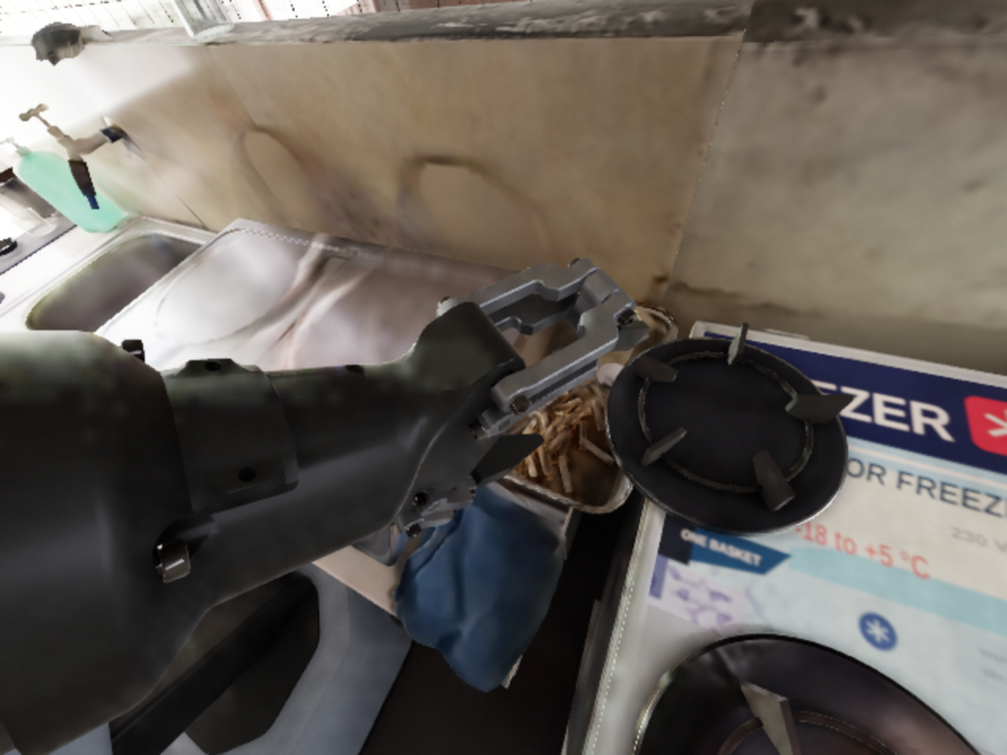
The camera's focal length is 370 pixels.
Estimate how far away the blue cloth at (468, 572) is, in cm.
38.1
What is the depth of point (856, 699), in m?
0.238
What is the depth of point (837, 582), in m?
0.280
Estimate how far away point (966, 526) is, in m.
0.286
